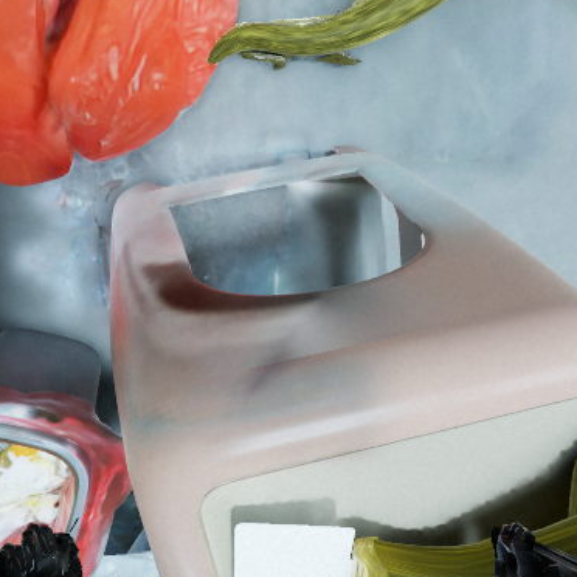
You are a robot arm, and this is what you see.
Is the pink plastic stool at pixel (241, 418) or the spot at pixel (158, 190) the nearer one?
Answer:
That's the pink plastic stool at pixel (241, 418).
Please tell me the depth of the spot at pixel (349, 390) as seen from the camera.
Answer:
The camera is 0.220 m from the spot at pixel (349, 390).
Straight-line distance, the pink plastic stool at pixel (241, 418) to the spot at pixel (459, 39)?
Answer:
It comes to 0.626 m.
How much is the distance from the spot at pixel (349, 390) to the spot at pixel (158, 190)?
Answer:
Looks like 0.413 m.
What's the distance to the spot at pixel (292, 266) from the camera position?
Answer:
The spot at pixel (292, 266) sits about 0.698 m away.
